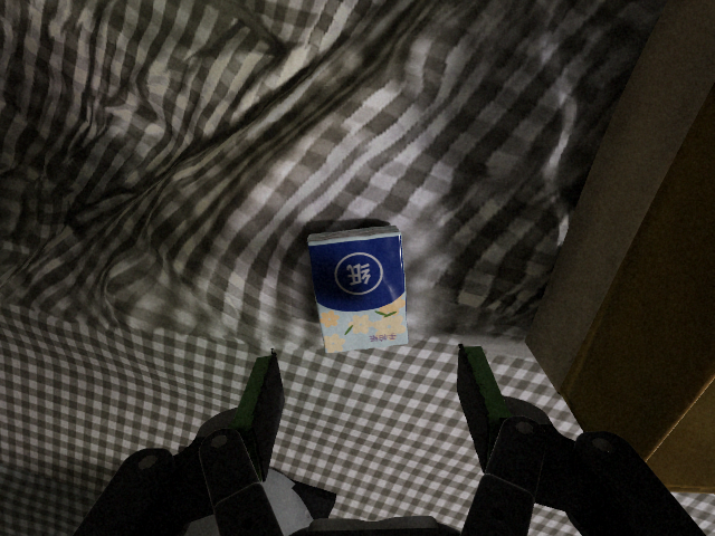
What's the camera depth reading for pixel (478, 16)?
Depth: 18.9 centimetres.
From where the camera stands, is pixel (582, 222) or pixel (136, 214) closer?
Pixel (582, 222) is closest.
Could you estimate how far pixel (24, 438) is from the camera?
Estimated at 41.3 centimetres.
